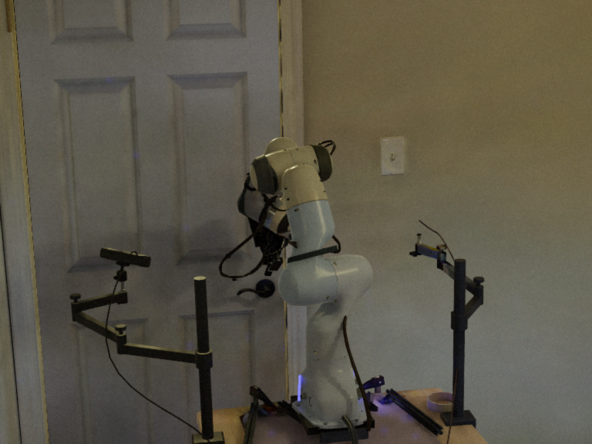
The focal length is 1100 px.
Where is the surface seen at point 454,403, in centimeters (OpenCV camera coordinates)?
(40.6, 46.5, 281.1)

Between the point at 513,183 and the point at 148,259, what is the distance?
1390 mm

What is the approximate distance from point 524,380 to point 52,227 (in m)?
1.736

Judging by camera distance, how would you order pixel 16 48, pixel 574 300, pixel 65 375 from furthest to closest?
pixel 574 300
pixel 65 375
pixel 16 48

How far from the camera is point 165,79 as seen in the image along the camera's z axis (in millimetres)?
3410

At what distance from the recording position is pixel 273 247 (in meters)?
3.417

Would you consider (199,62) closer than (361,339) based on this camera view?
Yes

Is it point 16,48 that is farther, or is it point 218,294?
point 218,294

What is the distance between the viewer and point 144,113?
11.234 ft

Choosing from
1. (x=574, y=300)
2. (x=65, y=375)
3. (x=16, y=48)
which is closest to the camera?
(x=16, y=48)

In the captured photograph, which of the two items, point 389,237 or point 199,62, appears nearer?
point 199,62

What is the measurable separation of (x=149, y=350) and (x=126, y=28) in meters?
1.120

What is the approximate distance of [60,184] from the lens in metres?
3.429

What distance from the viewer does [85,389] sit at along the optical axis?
361.6 cm

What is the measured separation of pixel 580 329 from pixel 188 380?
1398 mm

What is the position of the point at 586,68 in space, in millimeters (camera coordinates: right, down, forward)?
(974, -515, 3671)

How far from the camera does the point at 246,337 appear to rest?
367.8 cm

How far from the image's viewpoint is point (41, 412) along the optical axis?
3593 mm

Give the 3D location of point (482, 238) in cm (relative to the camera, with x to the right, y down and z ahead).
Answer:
(63.6, 5.7, 374.7)

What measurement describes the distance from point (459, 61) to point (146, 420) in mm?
1583

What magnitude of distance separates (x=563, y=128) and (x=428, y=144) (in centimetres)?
47.3

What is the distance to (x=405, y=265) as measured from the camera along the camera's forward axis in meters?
3.717

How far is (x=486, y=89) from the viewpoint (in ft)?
11.880
